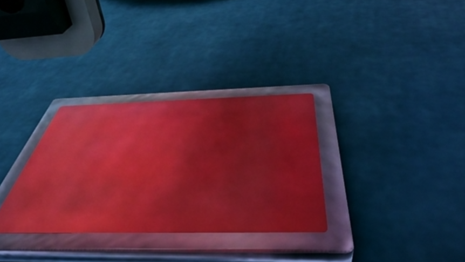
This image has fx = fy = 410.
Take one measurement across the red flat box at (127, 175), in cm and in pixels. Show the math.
Actual size ≈ 12.6 cm
Edge pixels: (6, 175), (343, 175)
Size in the image = 343 - 6 = 337 px
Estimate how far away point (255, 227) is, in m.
0.12
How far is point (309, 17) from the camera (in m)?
0.23
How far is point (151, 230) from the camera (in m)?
0.13
